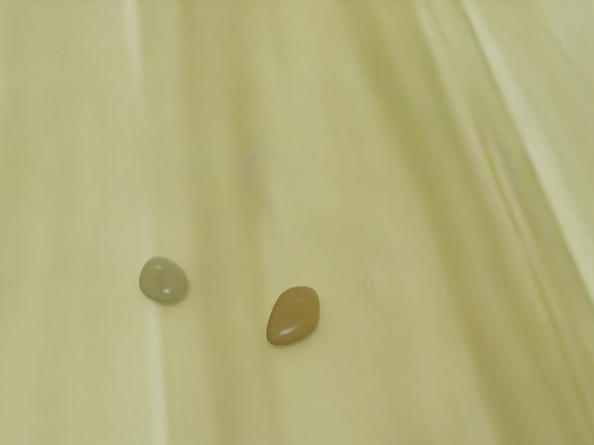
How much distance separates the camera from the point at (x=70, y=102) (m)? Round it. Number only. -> 0.27
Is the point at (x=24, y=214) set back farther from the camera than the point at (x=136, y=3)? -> no
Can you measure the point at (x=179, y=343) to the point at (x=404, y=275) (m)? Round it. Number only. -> 0.07
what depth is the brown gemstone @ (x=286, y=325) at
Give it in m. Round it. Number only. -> 0.21
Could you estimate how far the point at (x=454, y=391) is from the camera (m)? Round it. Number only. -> 0.21
